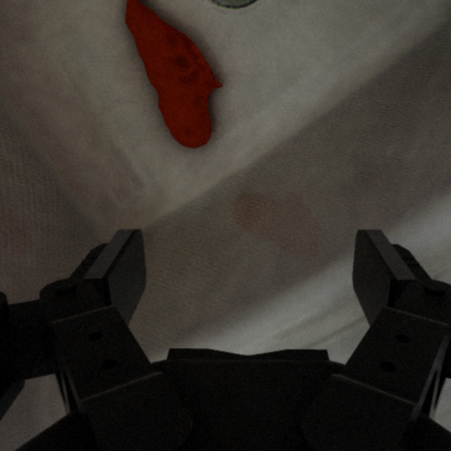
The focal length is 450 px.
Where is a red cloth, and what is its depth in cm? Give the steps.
Location: (177, 97)
Endpoints: (159, 17), (208, 140)
Apparent size = √((208 - 159)² + (140 - 17)²) = 132 px
True size ≈ 10.0 cm
Depth = focal length · true size / apparent size = 450 · 10.0 / 132 = 34.1 cm
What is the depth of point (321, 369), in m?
0.082
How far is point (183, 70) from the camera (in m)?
0.358
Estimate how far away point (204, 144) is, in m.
0.382
